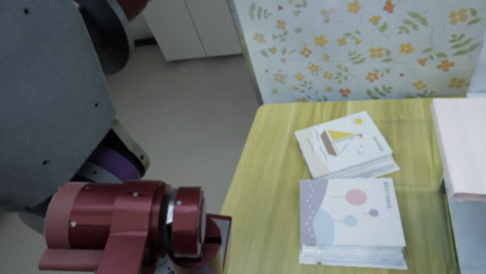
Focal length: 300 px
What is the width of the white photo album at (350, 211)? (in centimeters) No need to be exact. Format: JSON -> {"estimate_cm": 17}
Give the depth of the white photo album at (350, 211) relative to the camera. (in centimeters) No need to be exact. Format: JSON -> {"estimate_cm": 55}
